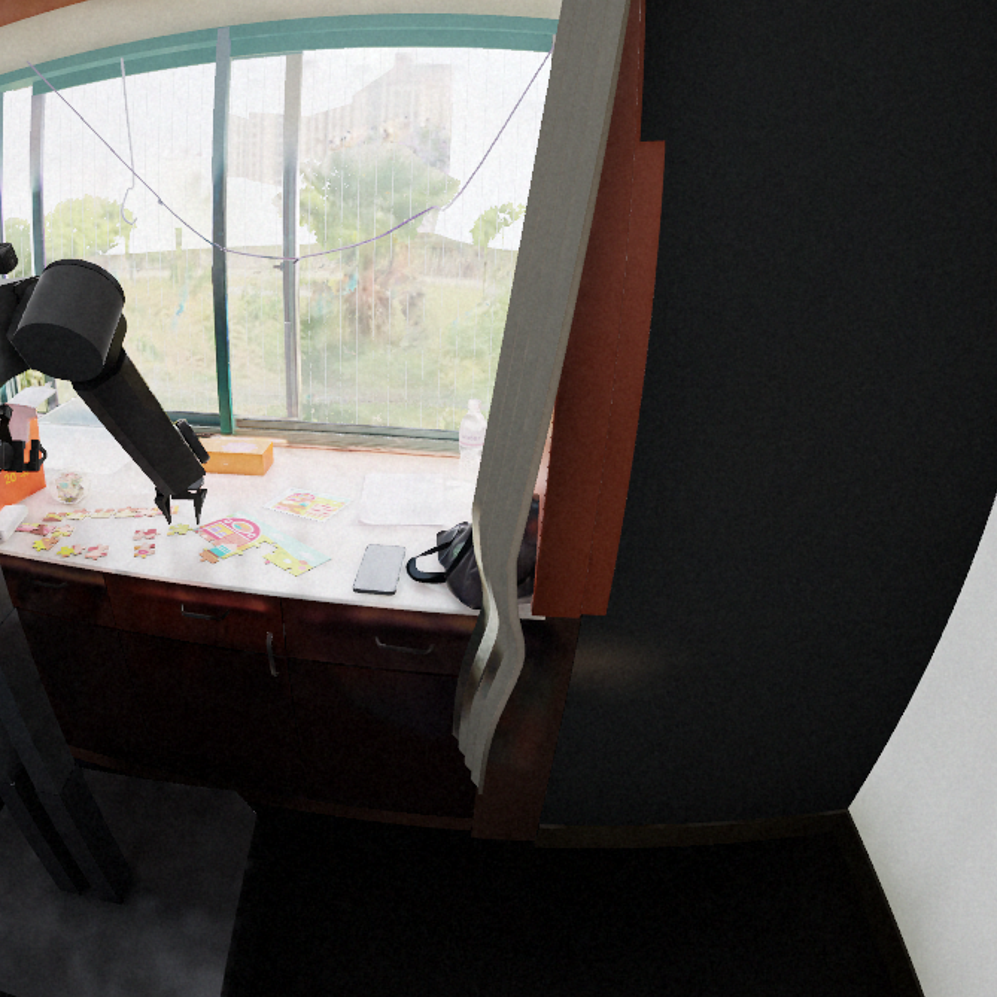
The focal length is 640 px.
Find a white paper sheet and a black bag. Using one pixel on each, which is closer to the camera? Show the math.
White paper sheet: pixel (394, 498), depth: about 157.3 cm
Black bag: pixel (459, 544), depth: about 125.7 cm
Compare the depths: 125.7 < 157.3
Answer: black bag
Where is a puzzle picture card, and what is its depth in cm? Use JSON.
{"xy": [297, 499], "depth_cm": 153.6}
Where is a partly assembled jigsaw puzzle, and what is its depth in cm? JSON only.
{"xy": [224, 529], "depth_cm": 137.2}
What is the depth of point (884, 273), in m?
0.876
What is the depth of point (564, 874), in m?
1.340
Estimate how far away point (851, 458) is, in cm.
100.1
